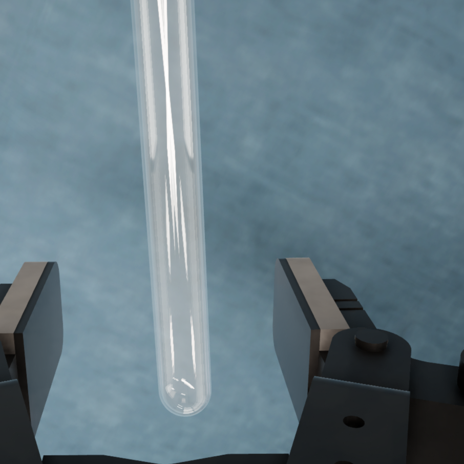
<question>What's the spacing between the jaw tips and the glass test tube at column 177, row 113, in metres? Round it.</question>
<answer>approximately 0.08 metres</answer>
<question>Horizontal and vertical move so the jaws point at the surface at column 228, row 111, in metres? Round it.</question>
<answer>right 0.02 metres and up 0.03 metres</answer>
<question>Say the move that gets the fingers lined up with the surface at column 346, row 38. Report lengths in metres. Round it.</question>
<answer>right 0.06 metres and up 0.05 metres</answer>
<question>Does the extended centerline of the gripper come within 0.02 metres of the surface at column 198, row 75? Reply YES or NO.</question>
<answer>NO</answer>
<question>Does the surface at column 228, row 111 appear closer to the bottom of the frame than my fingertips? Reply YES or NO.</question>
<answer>NO</answer>
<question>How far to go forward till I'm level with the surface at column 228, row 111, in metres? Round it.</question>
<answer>approximately 0.10 metres</answer>
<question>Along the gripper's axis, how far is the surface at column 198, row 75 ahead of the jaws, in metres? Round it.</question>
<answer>approximately 0.10 metres</answer>
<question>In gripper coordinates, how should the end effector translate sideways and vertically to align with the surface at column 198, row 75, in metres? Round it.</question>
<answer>right 0.01 metres and up 0.04 metres</answer>
